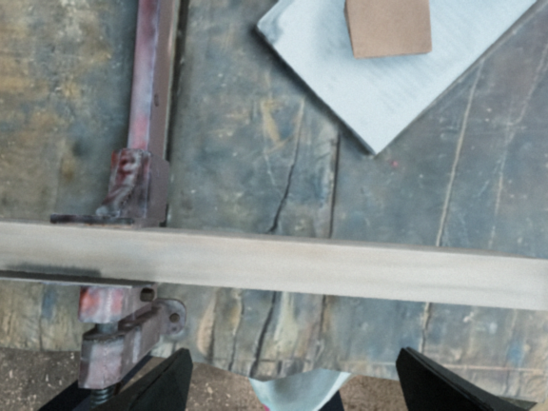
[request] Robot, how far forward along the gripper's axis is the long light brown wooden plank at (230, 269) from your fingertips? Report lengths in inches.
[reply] Ignoring sideways offset, the long light brown wooden plank at (230, 269) is ahead of the fingertips along the gripper's pointing direction by 3 in.
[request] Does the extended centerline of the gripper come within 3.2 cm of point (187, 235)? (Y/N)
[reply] N
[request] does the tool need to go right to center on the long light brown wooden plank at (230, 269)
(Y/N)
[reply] N
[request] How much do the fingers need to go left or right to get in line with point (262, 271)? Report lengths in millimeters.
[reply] The lateral offset of point (262, 271) from the gripper fingertips is 15 mm left.
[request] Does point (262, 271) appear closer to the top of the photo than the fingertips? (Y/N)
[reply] Y.
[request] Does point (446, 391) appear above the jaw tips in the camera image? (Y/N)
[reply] N.
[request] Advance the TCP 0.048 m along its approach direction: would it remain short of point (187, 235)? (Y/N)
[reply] Y
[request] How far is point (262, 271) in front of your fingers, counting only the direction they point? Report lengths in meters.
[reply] For the fingertips to be even with point (262, 271), the arm must advance 0.07 m.
